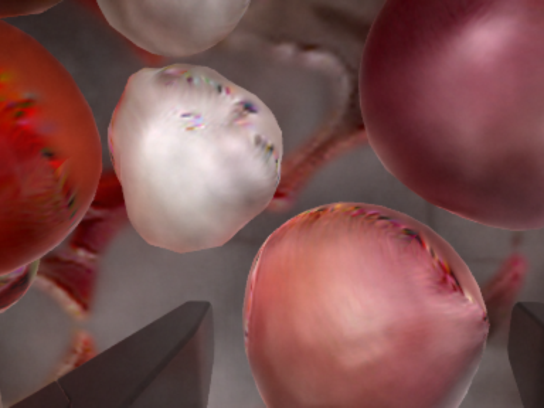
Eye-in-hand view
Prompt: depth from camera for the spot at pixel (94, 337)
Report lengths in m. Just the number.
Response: 0.137

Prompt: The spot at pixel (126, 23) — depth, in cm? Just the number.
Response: 8.9

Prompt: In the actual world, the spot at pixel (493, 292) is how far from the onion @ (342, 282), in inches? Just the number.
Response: 2.1

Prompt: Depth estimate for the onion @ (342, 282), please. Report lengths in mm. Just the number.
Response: 91

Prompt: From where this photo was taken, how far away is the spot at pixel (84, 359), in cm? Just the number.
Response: 14.0

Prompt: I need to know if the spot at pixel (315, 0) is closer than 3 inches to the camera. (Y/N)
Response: N

